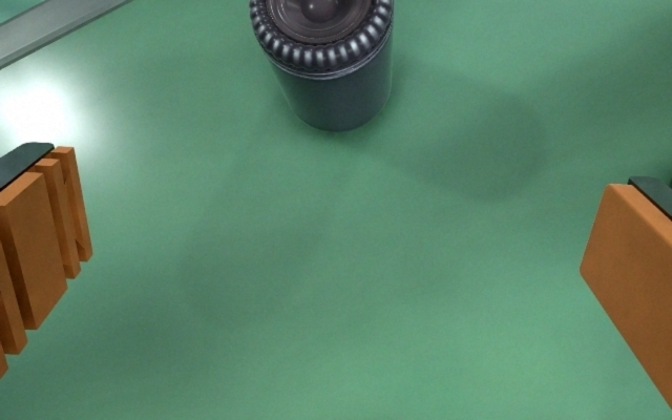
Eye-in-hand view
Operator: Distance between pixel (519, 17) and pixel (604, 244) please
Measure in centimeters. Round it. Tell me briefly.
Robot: That's roughly 27 cm.
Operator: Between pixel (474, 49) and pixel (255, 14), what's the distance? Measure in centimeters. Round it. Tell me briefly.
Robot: Somewhere around 14 cm.
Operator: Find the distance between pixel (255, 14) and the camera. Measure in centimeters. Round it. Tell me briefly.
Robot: It's 23 cm away.
